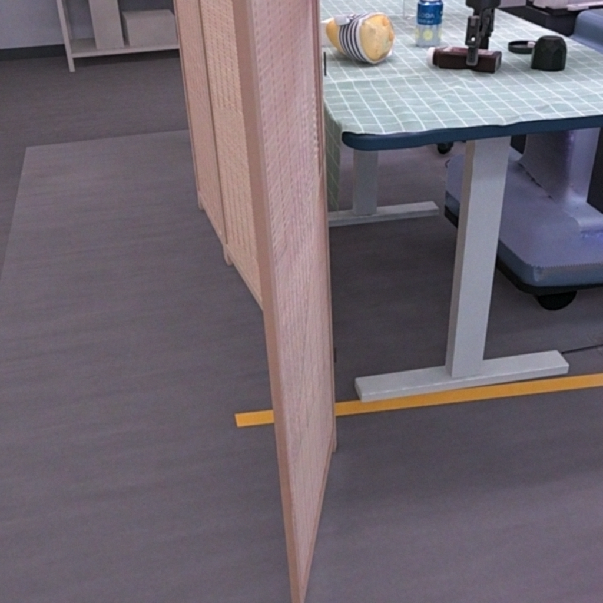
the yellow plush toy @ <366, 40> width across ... 10 centimetres
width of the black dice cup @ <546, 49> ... 7 centimetres
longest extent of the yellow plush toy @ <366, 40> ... 16 centimetres
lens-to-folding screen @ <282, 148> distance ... 98 centimetres
